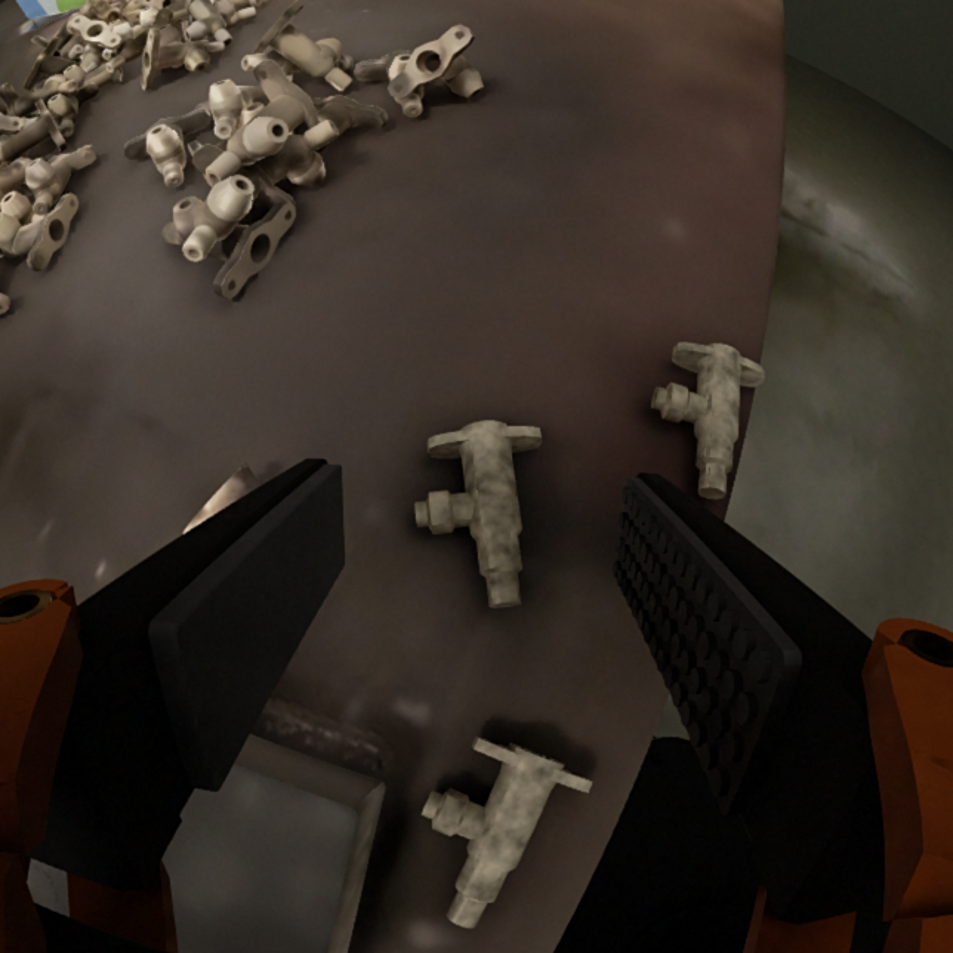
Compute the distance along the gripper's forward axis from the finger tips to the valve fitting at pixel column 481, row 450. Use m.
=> About 0.048 m.
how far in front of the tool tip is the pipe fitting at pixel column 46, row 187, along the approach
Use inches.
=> About 5.1 in.
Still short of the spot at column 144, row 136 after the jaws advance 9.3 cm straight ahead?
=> Yes.
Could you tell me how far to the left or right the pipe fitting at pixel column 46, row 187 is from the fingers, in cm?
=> 21.4 cm to the left.
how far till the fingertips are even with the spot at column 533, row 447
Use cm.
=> About 6.0 cm.
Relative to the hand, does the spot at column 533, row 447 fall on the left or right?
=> Right.
